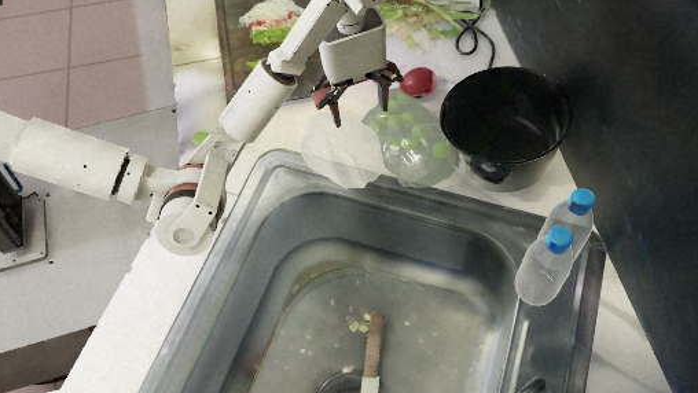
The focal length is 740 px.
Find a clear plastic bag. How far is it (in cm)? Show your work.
Pixel: (351, 157)
Endpoints: (307, 132), (381, 169)
Size in pixels = √((381 − 307)² + (169 − 132)²) = 83 px
Actual size ≈ 13.4 cm
Depth = focal length × actual size ÷ size in pixels = 740 × 13.4 ÷ 83 = 119.5 cm
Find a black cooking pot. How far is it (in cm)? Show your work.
Pixel: (510, 138)
Endpoints: (472, 184), (530, 68)
Size in pixels = √((530 − 472)² + (184 − 68)²) = 130 px
Actual size ≈ 21.3 cm
Depth = focal length × actual size ÷ size in pixels = 740 × 21.3 ÷ 130 = 121.2 cm
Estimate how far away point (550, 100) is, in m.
1.198
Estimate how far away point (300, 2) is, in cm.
145.1
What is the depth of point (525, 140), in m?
1.244
